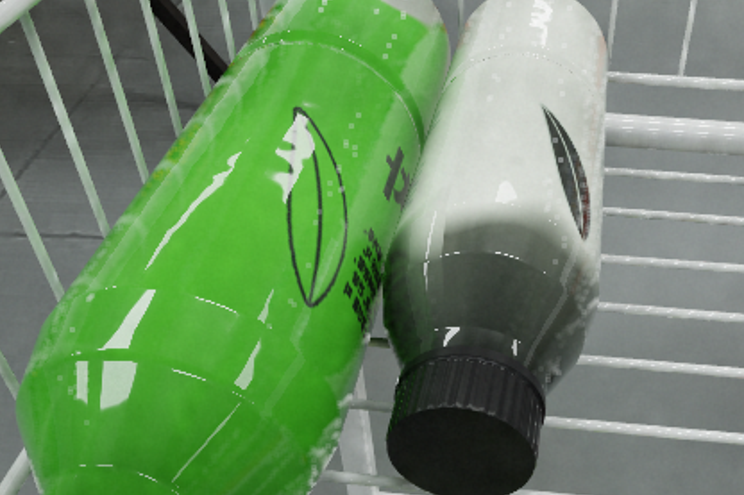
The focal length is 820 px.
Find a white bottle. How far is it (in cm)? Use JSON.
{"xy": [517, 254], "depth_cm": 17.5}
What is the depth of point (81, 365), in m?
0.139
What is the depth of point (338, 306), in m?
0.170
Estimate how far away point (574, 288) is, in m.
0.182
